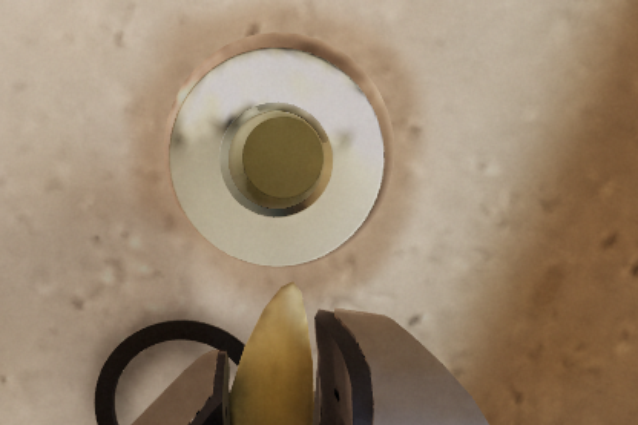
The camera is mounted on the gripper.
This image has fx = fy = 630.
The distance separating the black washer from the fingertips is six centimetres.
